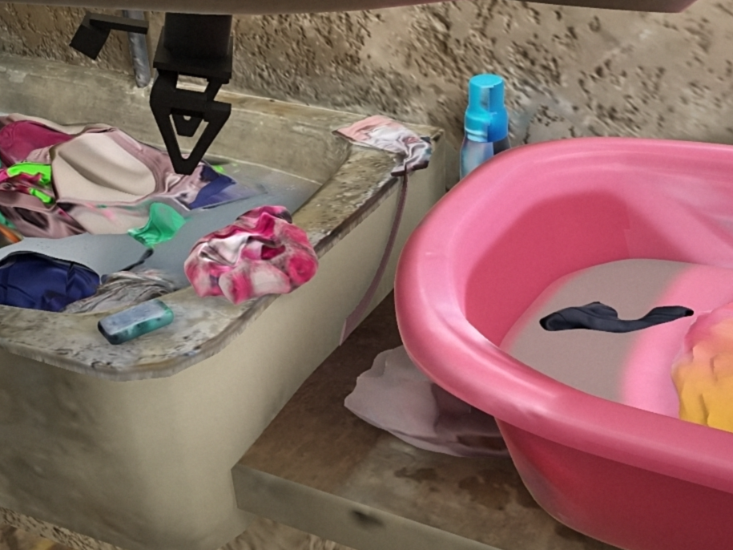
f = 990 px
**Question:** In this picture, how far from the camera is the surface at (x=347, y=121) (mm)? Leave out the unit.
**Answer:** 1237

**Question:** Tell me if the light blue soap bar at (x=136, y=317) is beyond 1300 millimetres from the camera.
**Answer:** No

**Question:** What depth does the camera see the black garment at (x=563, y=319) at (mm)? Leave out the unit.
**Answer:** 909

**Question:** So how far is the navy garment at (x=235, y=190) from the surface at (x=26, y=258) (mm)? Leave out the unit.
**Answer:** 289

**Question:** Depth to the navy garment at (x=235, y=190), please. (Unit: mm) Leave out the unit.
**Answer:** 1215

**Question:** Measure the straight-line distance from the surface at (x=726, y=148) to the light blue soap bar at (x=136, y=317). (Unit: mm) Leave out the unit.
**Answer:** 582

